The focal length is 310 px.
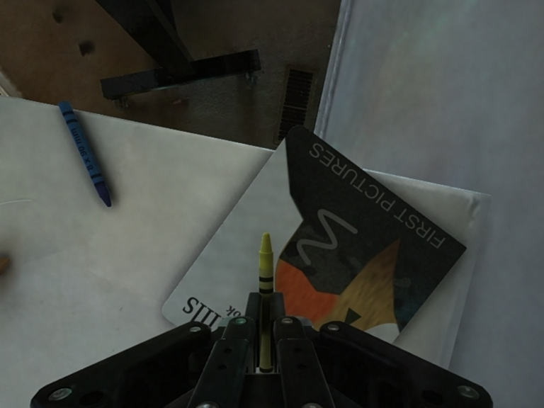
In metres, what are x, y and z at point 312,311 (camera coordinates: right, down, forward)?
(0.031, 0.083, 0.236)

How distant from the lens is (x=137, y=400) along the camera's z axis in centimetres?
10.8

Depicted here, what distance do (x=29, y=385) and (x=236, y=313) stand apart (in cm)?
19.1

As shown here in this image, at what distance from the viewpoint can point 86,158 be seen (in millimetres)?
235

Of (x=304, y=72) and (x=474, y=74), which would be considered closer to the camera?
(x=474, y=74)

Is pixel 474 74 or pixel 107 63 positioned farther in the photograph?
pixel 107 63

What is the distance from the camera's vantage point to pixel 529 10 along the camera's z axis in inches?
9.63

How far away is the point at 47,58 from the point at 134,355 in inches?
64.30

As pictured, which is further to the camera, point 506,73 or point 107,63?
point 107,63

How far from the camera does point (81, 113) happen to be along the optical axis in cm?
24.1

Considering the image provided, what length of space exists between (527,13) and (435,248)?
20.3cm

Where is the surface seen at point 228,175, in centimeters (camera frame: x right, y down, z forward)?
(-3.5, -2.3, 24.4)

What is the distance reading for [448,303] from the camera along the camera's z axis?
25.1 centimetres

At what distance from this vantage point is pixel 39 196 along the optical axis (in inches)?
9.67

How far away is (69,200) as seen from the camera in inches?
9.67

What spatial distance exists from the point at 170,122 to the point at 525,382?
1.343 meters

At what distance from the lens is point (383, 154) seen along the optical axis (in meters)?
0.516

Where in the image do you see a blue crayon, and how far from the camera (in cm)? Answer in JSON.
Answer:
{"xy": [64, 108], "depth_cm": 23.2}
